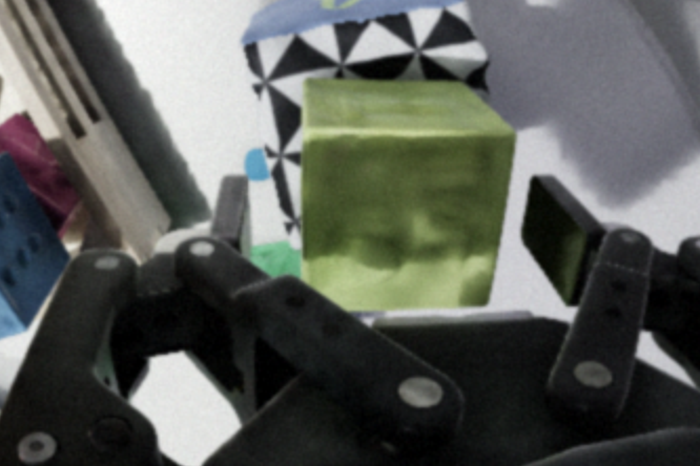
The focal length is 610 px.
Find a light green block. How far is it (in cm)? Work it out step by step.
Location: (371, 171)
Endpoints: (300, 193), (508, 198)
Apparent span = √((508 - 300)² + (198 - 193)²) = 208 px
True span ≈ 5.4 cm
Depth = focal length · true span / apparent span = 610 · 5.4 / 208 = 15.8 cm
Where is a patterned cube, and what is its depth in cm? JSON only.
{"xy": [389, 24], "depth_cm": 18.9}
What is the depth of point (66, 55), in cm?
25.9
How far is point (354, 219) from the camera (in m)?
0.154
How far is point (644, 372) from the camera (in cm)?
8.3
